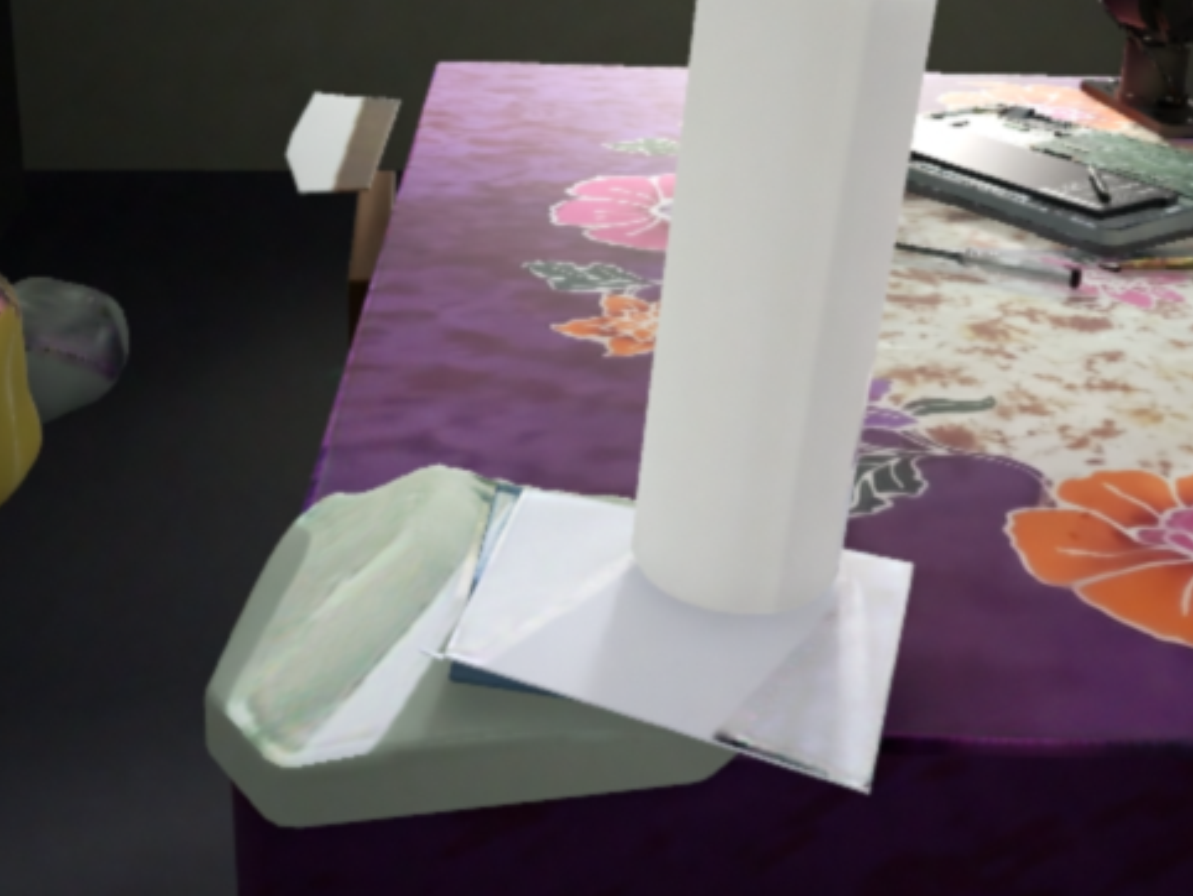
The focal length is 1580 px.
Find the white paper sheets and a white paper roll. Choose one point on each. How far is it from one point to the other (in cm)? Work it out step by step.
White paper sheets: pixel (629, 652), depth ≈ 50.7 cm
White paper roll: pixel (785, 345), depth ≈ 50.7 cm
Difference in the image plane ≈ 11.0 cm
Depth difference = 50.7 - 50.7 = 0.0 cm
Total distance = sqrt(difference in the image plane^2 + depth difference^2) = sqrt(11.0^2 + 0.0^2) = 11.0 cm
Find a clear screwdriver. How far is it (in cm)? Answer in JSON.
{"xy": [1045, 271], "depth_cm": 100.5}
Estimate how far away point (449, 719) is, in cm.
48.7
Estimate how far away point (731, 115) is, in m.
0.49
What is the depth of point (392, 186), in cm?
131.8
